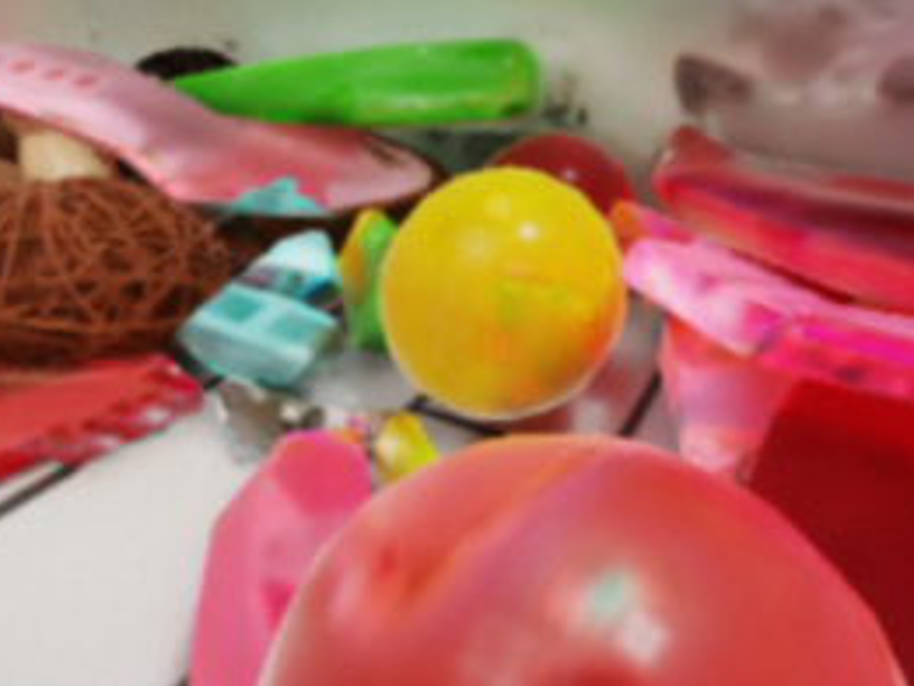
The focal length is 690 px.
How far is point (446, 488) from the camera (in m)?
0.06
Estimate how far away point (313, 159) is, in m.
0.25
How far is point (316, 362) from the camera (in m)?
0.20
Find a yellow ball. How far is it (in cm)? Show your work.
Pixel: (516, 306)
Endpoints: (502, 168), (502, 420)
Apparent span = 420 - 168 = 252 px
Actual span ≈ 6.0 cm
Depth = focal length × actual span / apparent span = 690 × 6.0 / 252 = 16.4 cm
